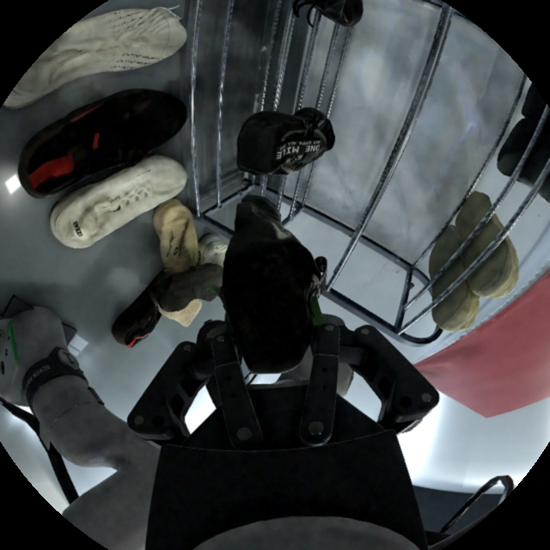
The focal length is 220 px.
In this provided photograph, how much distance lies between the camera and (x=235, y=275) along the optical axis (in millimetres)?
116

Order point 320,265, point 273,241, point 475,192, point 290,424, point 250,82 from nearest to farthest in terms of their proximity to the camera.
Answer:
1. point 290,424
2. point 273,241
3. point 320,265
4. point 475,192
5. point 250,82

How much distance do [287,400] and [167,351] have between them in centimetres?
77.7

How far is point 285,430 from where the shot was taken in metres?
0.07

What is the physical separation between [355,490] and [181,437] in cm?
7.9

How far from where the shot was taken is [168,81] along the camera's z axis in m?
0.23

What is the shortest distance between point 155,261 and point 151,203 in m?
0.17

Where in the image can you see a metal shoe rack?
(402, 338)

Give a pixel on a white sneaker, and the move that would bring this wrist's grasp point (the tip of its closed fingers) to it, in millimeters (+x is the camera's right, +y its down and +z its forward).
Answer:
(172, 46), offset (-147, -349, 10)

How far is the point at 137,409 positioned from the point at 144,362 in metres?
0.69

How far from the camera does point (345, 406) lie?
0.250 feet

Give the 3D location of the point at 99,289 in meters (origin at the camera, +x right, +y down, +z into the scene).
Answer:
(-0.348, 0.028, 0.341)

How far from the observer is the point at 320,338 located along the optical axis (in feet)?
0.36

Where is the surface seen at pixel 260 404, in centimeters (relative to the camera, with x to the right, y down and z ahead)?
(-0.6, 5.4, 8.1)

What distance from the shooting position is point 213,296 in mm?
598

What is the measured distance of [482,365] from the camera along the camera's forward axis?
0.49 meters

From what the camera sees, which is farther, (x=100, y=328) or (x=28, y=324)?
(x=100, y=328)

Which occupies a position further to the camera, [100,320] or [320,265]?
[100,320]

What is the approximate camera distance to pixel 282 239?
15.6cm
